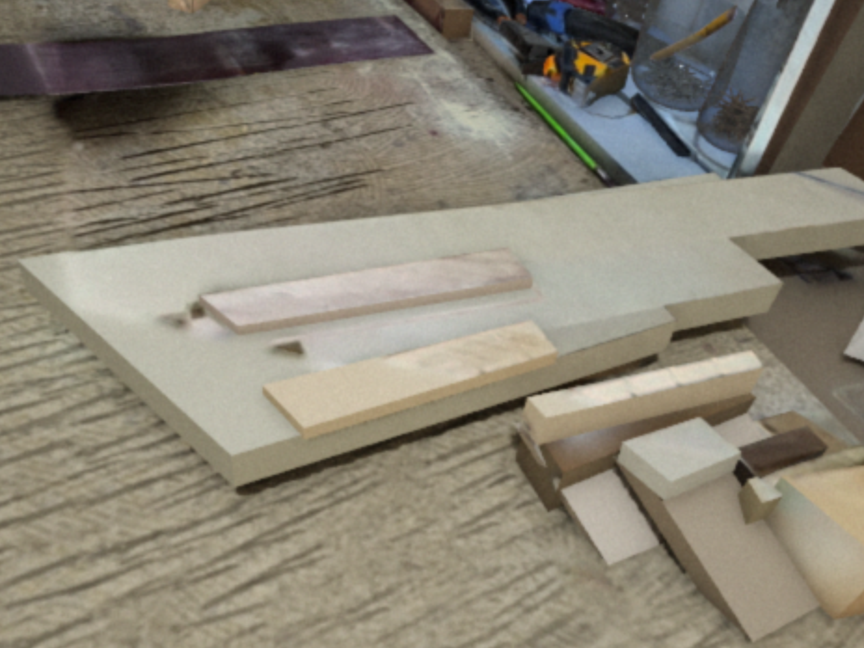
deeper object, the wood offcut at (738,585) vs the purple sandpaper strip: the purple sandpaper strip
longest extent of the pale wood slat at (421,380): 16.1cm
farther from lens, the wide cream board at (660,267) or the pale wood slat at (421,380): the wide cream board
